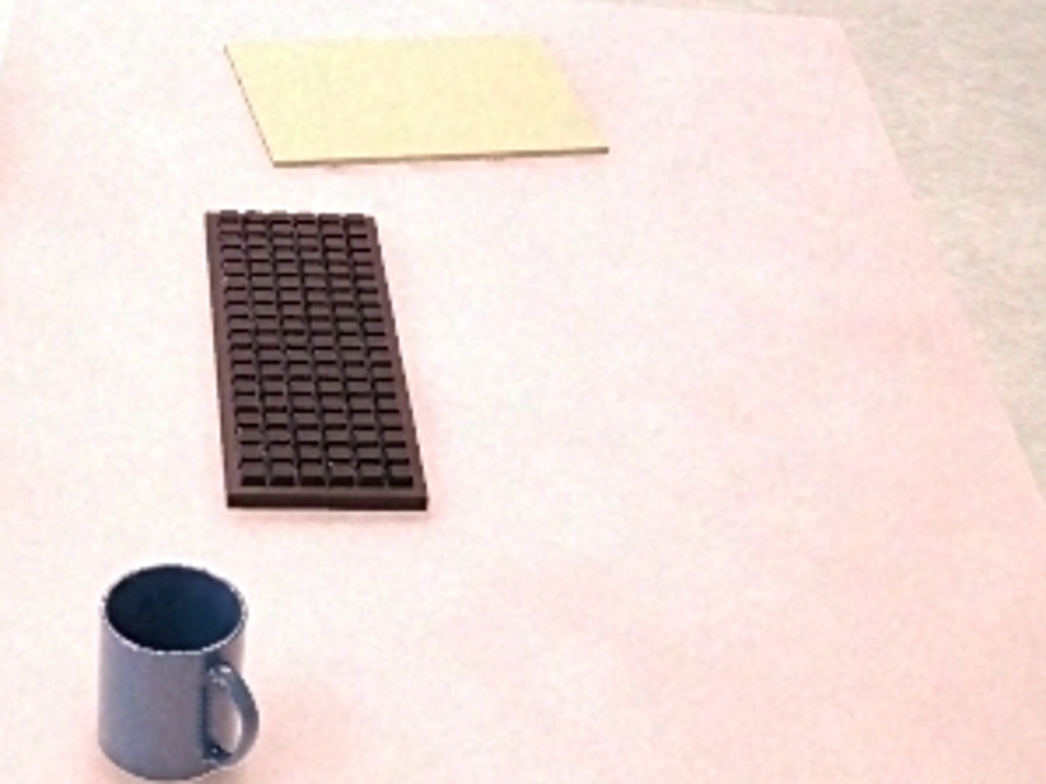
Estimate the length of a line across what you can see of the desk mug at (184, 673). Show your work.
Real size ≈ 8.2 cm
Edge pixels: (97, 673), (244, 673)
Apparent size = 244 - 97 = 147 px
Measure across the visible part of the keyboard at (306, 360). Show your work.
Real size ≈ 13.3 cm
Edge pixels: (214, 368), (401, 353)
Apparent size = √((401 - 214)² + (368 - 353)²) = 188 px
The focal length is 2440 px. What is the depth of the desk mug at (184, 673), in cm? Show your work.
Depth = focal length · real size / apparent size = 2440 · 8.2 / 147 = 136.1 cm
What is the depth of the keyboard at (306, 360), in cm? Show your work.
Depth = focal length · real size / apparent size = 2440 · 13.3 / 188 = 172.6 cm
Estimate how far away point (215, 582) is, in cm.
134.5
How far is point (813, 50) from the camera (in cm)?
219.3
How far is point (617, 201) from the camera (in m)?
1.93
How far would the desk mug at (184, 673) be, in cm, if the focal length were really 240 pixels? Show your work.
Depth = focal length · real size / apparent size = 240 · 8.2 / 147 = 13.4 cm
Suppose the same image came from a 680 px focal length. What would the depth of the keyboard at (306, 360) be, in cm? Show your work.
Depth = focal length · real size / apparent size = 680 · 13.3 / 188 = 48.1 cm
